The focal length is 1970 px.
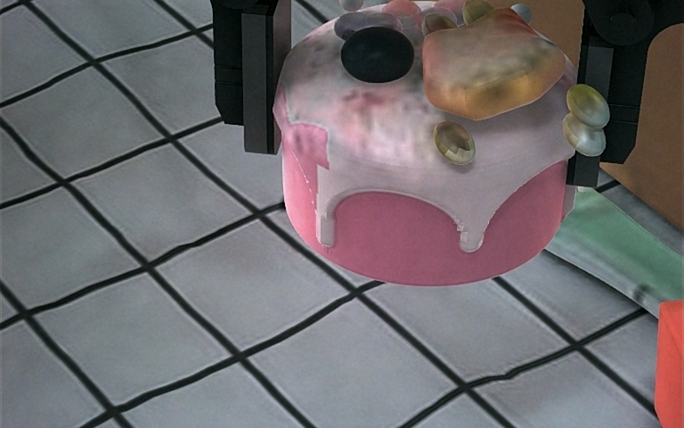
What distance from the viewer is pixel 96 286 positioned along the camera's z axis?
0.548m

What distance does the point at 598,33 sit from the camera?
400 millimetres

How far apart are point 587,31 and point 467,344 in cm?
14.2

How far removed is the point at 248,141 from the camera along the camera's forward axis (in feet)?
1.394

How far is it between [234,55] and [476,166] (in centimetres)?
5.9

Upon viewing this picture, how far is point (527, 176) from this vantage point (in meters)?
0.401

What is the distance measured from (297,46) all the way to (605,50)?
7.0 centimetres

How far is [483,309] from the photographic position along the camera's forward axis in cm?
53.7

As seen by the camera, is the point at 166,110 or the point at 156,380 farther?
the point at 166,110

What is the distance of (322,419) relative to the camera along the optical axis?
1.657 feet

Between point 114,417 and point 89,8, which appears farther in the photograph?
point 89,8

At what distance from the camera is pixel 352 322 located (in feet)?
1.740

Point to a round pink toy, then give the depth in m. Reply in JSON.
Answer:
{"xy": [490, 139], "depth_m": 0.399}

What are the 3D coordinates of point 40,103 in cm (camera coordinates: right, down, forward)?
(-9.5, -3.5, 61.8)

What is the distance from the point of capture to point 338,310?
21.04 inches

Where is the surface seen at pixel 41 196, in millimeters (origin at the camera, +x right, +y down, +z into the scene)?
(-89, -5, 580)

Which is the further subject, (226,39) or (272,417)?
(272,417)

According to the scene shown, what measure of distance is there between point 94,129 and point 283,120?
20.4 cm
